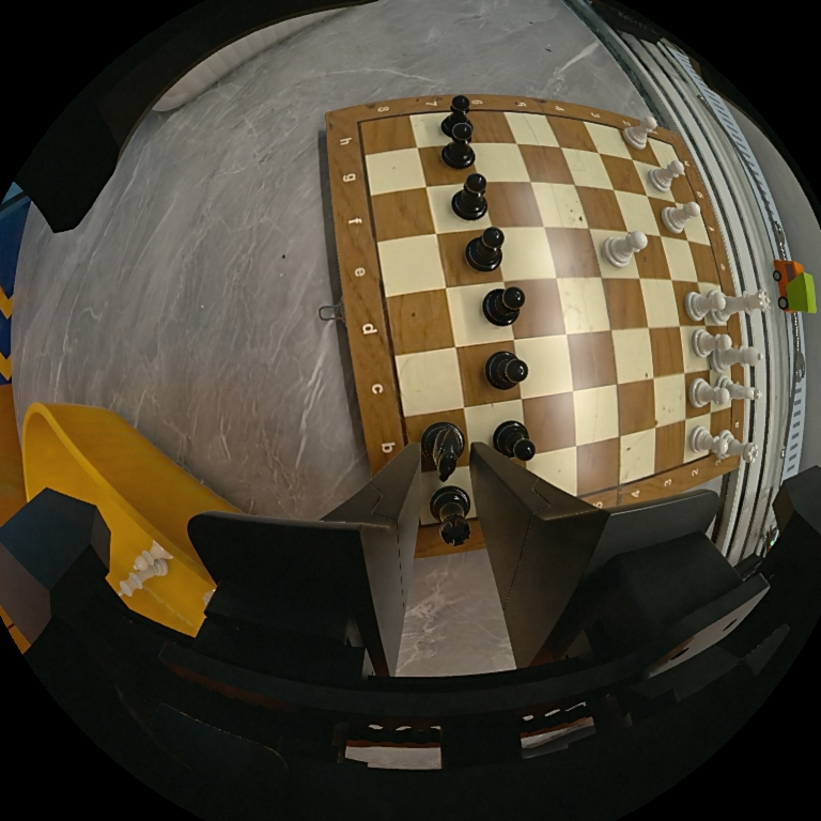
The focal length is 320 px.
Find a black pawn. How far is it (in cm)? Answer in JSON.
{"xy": [510, 375], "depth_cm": 10.6}
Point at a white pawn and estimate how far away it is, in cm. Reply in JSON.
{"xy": [699, 337], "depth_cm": 11.6}
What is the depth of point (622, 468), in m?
0.133
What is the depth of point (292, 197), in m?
0.133
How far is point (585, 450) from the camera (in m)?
0.132
